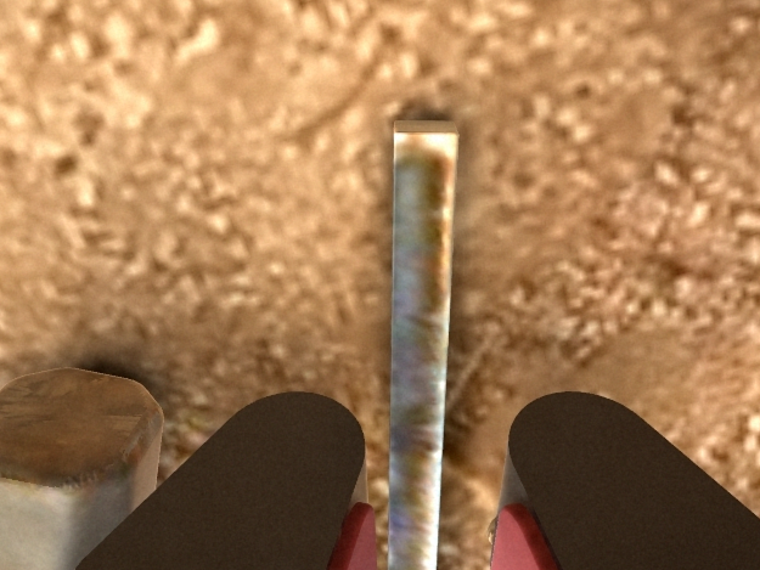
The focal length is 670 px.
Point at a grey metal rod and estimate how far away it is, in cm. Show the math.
Position in the image: (423, 340)
Endpoints: (390, 385), (446, 386)
Span in the image = √((446 − 390)² + (386 − 385)²) = 56 px
Actual span ≈ 1.1 cm
Distance = focal length × actual span ÷ span in the image = 670 × 1.1 ÷ 56 = 13.2 cm
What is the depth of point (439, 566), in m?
0.17
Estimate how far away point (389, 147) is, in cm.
12.7
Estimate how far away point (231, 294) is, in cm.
13.9
